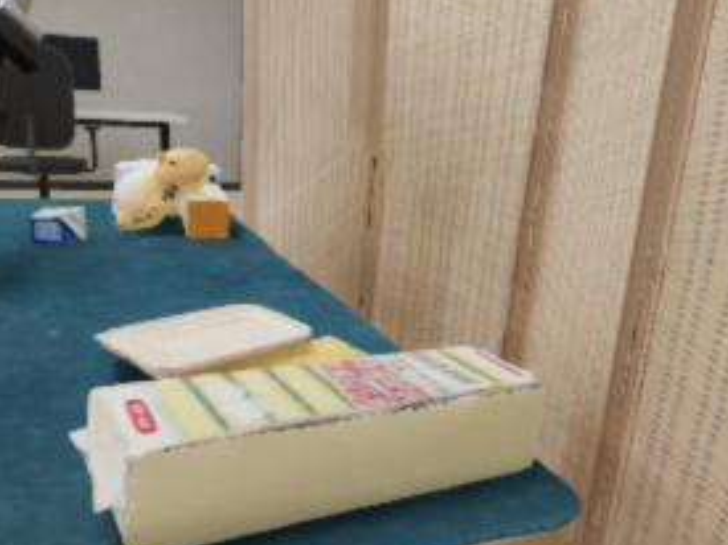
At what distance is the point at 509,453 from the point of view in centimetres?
52.7

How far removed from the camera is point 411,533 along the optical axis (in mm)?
454

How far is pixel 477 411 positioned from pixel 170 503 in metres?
0.220

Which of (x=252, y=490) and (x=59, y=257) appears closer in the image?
(x=252, y=490)

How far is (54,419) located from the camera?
579 mm

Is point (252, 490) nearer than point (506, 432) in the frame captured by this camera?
Yes

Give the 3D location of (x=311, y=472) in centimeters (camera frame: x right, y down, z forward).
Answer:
(-3.3, 12.7, 44.1)

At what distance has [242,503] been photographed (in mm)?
421

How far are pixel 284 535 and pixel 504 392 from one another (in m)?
0.186

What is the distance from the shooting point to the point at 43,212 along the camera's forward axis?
46.79 inches

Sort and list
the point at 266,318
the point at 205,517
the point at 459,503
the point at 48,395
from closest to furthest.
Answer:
the point at 205,517, the point at 459,503, the point at 48,395, the point at 266,318

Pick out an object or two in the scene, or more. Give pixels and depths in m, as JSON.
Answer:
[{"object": "white rectangular container", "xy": [189, 342], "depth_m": 0.689}, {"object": "yellow plush toy", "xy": [138, 199], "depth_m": 1.295}]

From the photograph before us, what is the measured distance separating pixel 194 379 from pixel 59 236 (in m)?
0.787

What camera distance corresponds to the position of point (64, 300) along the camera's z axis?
34.98 inches

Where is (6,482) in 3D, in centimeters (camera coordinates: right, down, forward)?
(-24.7, 14.6, 48.4)

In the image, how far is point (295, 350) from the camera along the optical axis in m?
0.722

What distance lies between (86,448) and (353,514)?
0.181 metres

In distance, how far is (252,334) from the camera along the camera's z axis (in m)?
0.722
